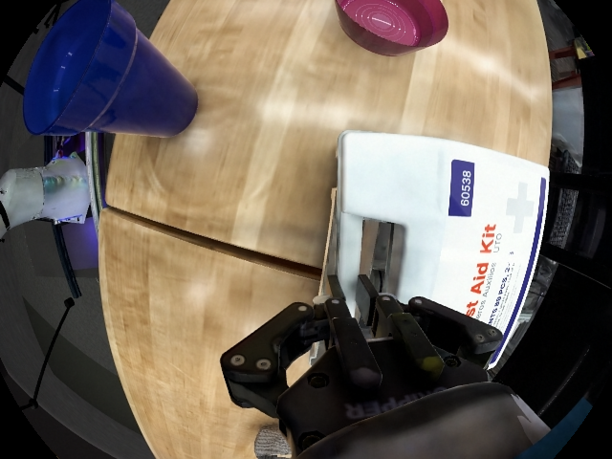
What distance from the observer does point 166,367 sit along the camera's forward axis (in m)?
0.267

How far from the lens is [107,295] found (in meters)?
0.237

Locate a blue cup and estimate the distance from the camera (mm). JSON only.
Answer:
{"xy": [123, 97], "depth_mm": 90}

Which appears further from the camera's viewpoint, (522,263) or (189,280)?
(189,280)

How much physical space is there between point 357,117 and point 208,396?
0.434m

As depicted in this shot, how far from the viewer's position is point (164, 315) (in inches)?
9.62

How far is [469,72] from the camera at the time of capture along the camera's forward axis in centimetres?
18.7

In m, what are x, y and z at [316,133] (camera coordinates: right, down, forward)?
(0.009, -0.090, 0.205)

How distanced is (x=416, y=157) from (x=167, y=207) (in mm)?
232

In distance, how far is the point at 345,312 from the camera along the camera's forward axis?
0.360 ft

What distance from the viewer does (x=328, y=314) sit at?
0.110 meters

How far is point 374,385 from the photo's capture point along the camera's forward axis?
6.0 centimetres

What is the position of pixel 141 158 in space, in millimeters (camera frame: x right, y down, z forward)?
(-180, -78, 201)

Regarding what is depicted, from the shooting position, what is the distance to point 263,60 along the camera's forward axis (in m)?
0.185

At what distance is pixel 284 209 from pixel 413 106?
0.172 meters

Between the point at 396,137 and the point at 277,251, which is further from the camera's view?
the point at 277,251

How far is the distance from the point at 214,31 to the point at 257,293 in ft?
0.962
